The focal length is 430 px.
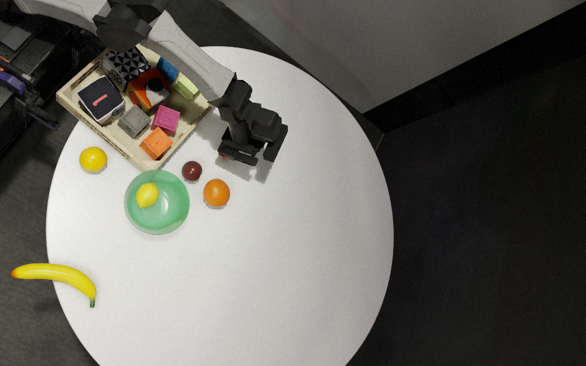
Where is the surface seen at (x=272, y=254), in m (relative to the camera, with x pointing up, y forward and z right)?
(-0.199, 1.199, -0.058)

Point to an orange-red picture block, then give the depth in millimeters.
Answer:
(138, 90), 1011 millimeters

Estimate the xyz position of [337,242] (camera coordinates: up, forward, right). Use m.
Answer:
(-0.178, 1.308, 0.130)

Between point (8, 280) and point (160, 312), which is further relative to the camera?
point (8, 280)

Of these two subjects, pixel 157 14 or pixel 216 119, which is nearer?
pixel 157 14

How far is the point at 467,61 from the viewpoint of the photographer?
179.7 cm

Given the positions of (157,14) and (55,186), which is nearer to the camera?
(157,14)

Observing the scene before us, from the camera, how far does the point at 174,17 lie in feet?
6.441

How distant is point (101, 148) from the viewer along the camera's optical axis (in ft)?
3.363

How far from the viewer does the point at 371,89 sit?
85.99 inches

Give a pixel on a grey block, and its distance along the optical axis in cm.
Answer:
(139,118), 102.6 cm

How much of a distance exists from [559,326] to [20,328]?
5.386ft

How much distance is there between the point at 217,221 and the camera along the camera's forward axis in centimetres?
113.8

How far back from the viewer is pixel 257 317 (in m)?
1.148

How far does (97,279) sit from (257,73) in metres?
0.710

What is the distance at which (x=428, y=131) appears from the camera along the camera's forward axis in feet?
6.648

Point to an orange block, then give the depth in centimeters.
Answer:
(153,142), 103.2 centimeters

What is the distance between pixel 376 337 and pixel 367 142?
64.7cm

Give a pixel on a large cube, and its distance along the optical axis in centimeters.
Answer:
[102, 103], 96.0 centimeters

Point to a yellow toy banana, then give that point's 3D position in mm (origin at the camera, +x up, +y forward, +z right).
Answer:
[84, 282], at (-218, 931, -460)

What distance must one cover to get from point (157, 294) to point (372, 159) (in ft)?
2.571

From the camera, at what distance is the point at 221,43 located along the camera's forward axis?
206.0cm
